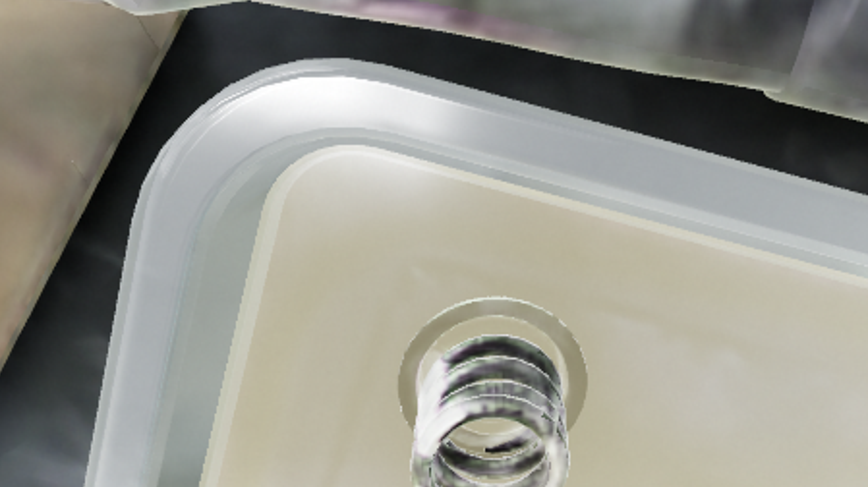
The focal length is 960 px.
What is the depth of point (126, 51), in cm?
11.1
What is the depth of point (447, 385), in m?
0.117
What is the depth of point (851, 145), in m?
0.123
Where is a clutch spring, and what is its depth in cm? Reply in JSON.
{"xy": [536, 399], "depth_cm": 11.4}
